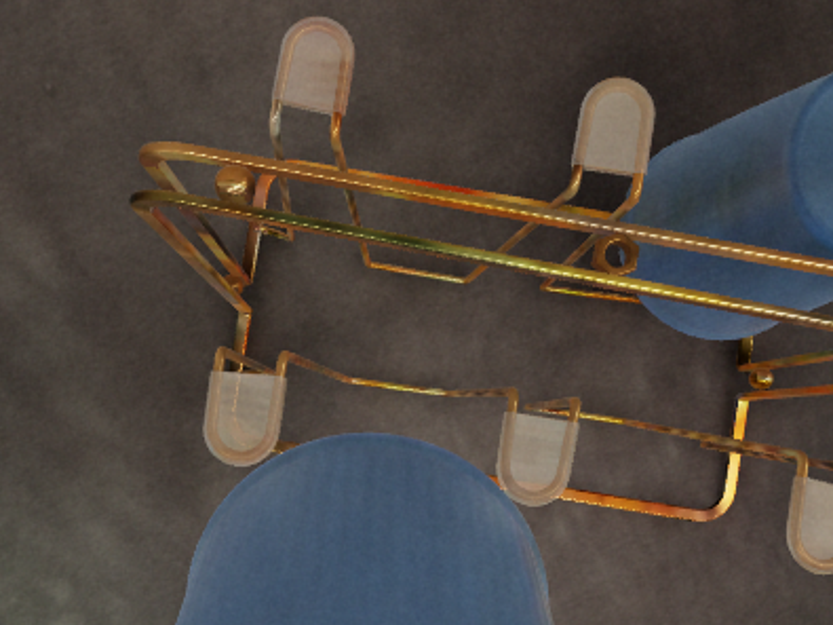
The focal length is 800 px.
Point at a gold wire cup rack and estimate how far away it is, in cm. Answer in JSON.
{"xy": [243, 425], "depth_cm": 21.2}
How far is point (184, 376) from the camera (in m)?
0.353
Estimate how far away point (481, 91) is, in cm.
36.1
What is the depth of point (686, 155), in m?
0.278
